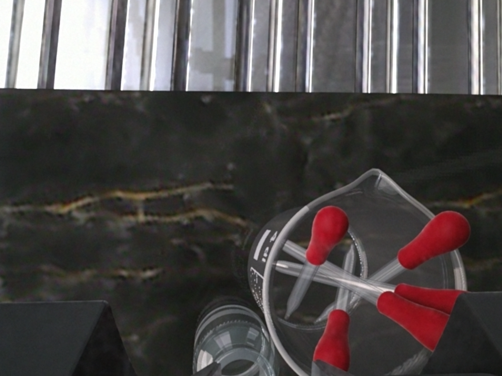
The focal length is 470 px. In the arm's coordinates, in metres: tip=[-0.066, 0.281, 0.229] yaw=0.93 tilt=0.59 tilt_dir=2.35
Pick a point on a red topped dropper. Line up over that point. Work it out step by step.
Red topped dropper: pixel (429, 321)
Where the gripper would land: (238, 303)
Gap right in the image: about 0.060 m
Gap up in the image: about 0.012 m (measured parallel to the ground, though from here the point appears below the landing spot)
Image right, in the arm's axes = (cos(yaw), sin(yaw)) = (cos(0.93), sin(0.93)) = (0.598, 0.802)
Image up, in the arm's axes = (-sin(yaw), cos(yaw)) = (-0.802, 0.598)
Move = gap right * image right + gap up * image up = 0.060 * (0.598, 0.802) + 0.012 * (-0.802, 0.598) = (0.026, 0.055) m
New position = tip + move = (-0.066, 0.281) + (0.026, 0.055) = (-0.040, 0.336) m
Distance to move = sqrt(0.026^2 + 0.055^2) = 0.061 m
Lined up to begin with (within 0.02 m)? 0.061 >= 0.02, so no
